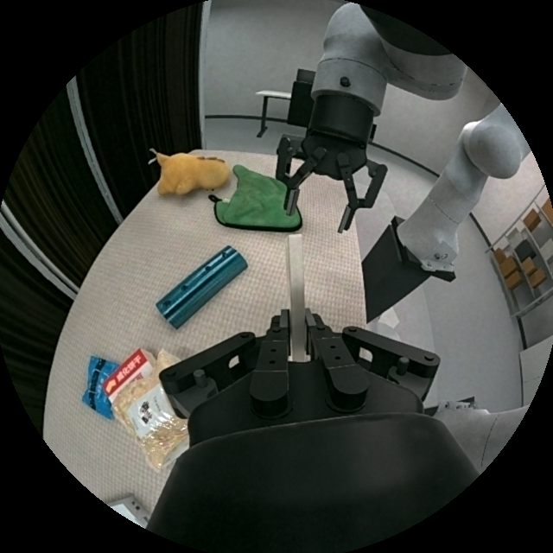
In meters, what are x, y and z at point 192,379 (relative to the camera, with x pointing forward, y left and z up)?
(0.071, 0.036, -0.045)

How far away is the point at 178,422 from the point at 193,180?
0.490 metres

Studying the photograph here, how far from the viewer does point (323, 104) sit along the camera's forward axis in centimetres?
15.1

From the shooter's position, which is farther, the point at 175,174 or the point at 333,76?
the point at 175,174

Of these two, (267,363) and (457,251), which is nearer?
(267,363)

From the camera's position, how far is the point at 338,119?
152 millimetres

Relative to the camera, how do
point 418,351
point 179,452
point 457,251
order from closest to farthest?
point 418,351, point 179,452, point 457,251

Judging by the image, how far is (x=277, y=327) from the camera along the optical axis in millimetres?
113

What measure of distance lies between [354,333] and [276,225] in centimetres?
34.2

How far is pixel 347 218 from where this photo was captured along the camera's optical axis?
0.762 feet

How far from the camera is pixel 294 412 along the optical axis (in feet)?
0.170

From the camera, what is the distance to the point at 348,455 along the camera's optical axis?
0.016m

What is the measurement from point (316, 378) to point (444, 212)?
46.0 centimetres

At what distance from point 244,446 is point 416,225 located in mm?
524

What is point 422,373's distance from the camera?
0.202ft

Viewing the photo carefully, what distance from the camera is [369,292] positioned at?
571 millimetres

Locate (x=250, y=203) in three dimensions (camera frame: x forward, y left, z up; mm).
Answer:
(435, 62, 171)
